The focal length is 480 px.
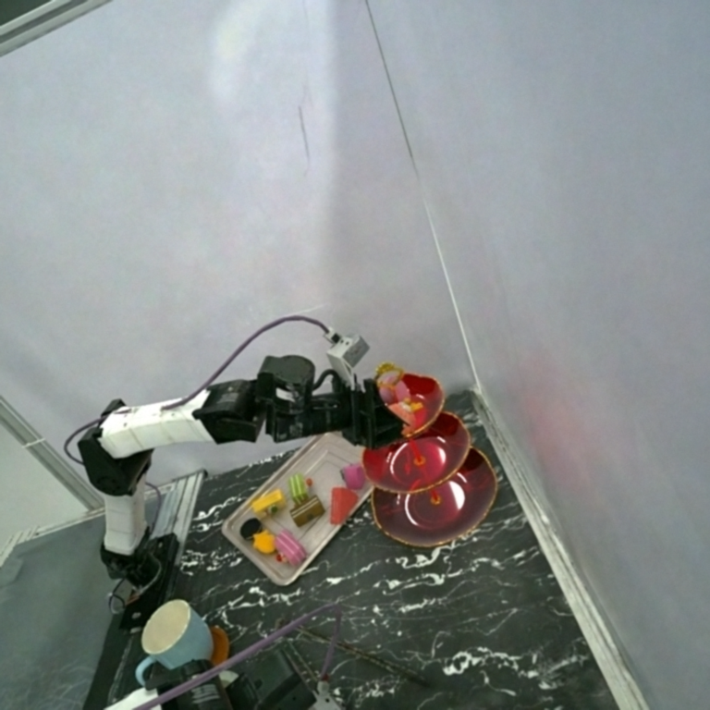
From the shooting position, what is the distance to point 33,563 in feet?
3.89

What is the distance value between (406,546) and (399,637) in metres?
0.15

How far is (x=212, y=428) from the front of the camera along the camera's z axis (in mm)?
644

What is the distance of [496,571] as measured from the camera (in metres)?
0.75

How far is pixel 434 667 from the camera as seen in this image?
2.208 feet

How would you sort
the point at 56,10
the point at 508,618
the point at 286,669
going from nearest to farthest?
the point at 286,669 < the point at 508,618 < the point at 56,10

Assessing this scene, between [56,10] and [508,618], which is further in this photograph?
[56,10]

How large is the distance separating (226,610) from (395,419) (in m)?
0.51

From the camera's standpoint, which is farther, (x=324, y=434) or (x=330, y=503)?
(x=324, y=434)

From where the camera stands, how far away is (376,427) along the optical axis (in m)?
0.69

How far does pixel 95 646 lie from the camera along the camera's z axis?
91.4cm

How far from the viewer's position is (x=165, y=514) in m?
1.16

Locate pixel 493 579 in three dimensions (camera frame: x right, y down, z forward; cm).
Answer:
(21.6, 35.1, 74.5)

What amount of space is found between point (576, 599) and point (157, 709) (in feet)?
1.84

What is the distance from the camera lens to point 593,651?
628mm

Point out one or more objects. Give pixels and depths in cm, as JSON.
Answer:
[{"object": "salmon pink round cake", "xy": [401, 411], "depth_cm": 71.4}, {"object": "blue mug", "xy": [179, 626], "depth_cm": 81.6}, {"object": "yellow rectangular cake", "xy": [265, 504], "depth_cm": 101.7}, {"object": "green striped cake", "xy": [300, 485], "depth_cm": 102.3}, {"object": "red cake slice", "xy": [338, 508], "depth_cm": 92.8}, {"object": "brown striped cake", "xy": [313, 508], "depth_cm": 96.1}]

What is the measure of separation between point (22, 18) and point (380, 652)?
1.13 metres

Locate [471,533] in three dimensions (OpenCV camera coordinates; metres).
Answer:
(0.200, 0.309, 0.821)
